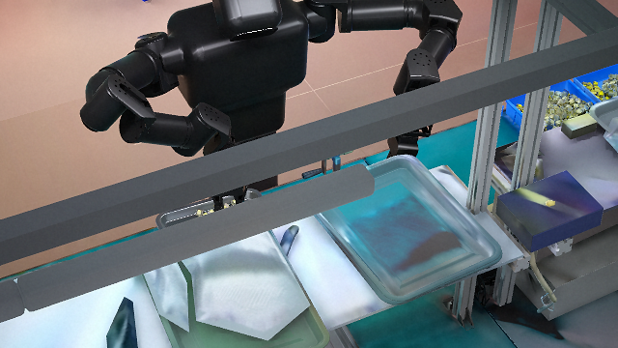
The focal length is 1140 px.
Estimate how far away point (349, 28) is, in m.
2.97
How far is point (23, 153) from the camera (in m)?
4.32
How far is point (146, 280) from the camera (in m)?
2.32
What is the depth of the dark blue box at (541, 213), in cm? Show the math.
Actual size ≈ 19.3 cm
Endpoints: (507, 227), (589, 194)
Apparent size = √((589 - 507)² + (227 - 194)²) = 88 px
Distance from the camera = focal length × actual size / apparent size = 1140 × 19.3 / 88 = 250.0 cm
